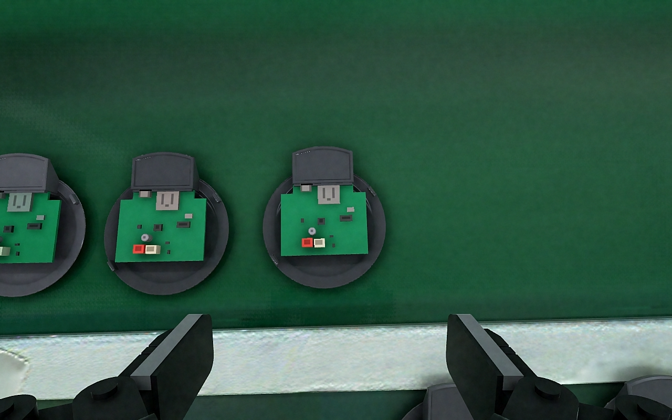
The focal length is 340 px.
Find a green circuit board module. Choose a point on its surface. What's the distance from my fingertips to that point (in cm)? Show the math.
Where the fingertips would meet: at (329, 330), depth: about 12.9 cm
Green circuit board module: at (162, 211), depth: about 23.9 cm
Forward = object depth - fingertip depth = 23.9 - 12.9 = 11.0 cm
Right of the fingertips: about -12.0 cm
Down from the fingertips: about -4.5 cm
Total distance = sqrt(forward^2 + right^2 + down^2) = sqrt(11.0^2 + (-12.0)^2 + (-4.5)^2) = 16.9 cm
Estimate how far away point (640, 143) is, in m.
0.266
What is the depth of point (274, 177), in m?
0.259
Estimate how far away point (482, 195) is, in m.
0.257
